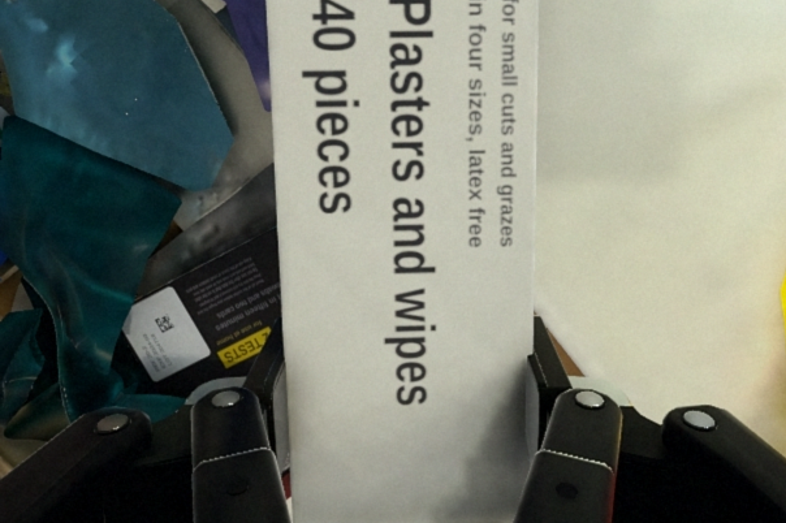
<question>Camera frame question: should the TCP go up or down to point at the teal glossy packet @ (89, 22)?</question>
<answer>The gripper should go up.</answer>
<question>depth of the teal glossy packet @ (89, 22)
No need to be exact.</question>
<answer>The depth is 36 cm.</answer>
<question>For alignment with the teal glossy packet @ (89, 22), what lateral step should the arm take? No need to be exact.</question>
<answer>It's 19 cm to the left.</answer>
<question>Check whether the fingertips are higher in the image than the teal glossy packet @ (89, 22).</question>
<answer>No.</answer>
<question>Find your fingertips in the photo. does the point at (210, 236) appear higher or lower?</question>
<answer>In the photo, the point at (210, 236) appears higher than the fingertips.</answer>
